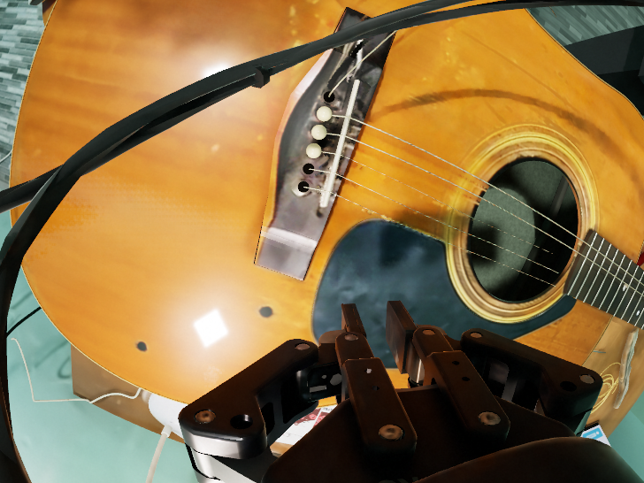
Looking at pixel x=366, y=399 and pixel x=394, y=311, the one further back is pixel x=394, y=311.
Looking at pixel x=209, y=225 and pixel x=166, y=119, the one further back is pixel x=209, y=225.
Measured point to point, pixel x=394, y=311 and pixel x=366, y=399 are 7.7 cm apart.
